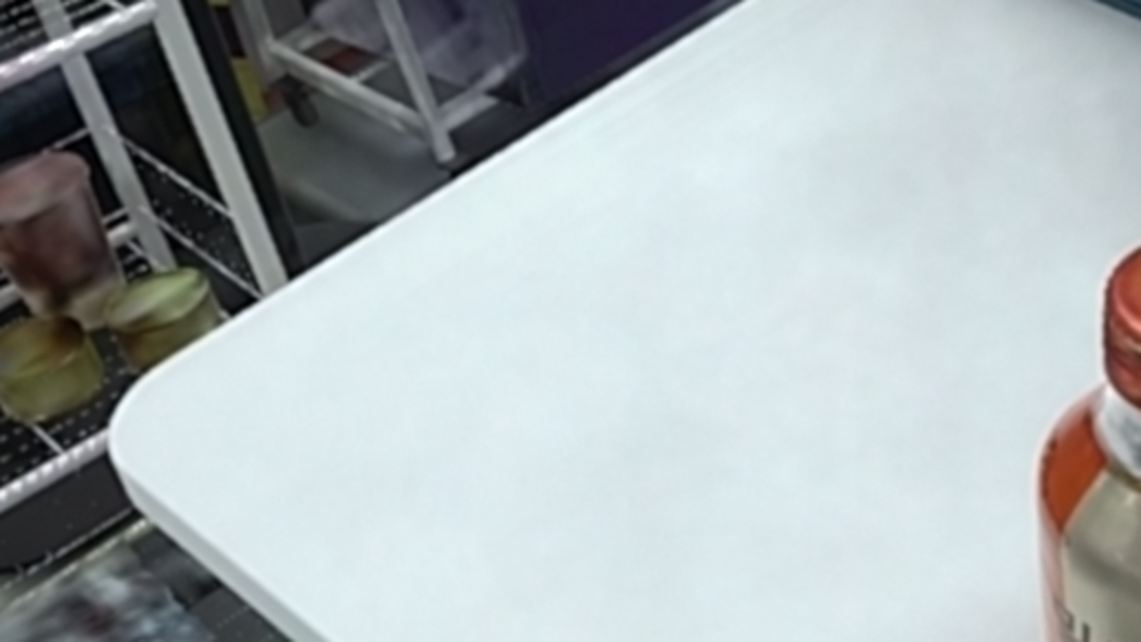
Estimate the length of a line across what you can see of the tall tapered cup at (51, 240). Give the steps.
True size: about 8.2 cm
Edge pixels: (8, 275), (96, 206)
Size in pixels = sqrt((96 - 8)^2 + (275 - 206)^2) = 112 px
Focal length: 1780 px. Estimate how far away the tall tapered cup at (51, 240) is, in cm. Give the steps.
Depth = focal length * true size / size in pixels = 1780 * 8.2 / 112 = 130.3 cm
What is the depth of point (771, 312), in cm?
53.6
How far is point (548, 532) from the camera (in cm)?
47.4
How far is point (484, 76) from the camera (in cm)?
201.3
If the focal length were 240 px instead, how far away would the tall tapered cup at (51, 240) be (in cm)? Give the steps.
Depth = focal length * true size / size in pixels = 240 * 8.2 / 112 = 17.6 cm
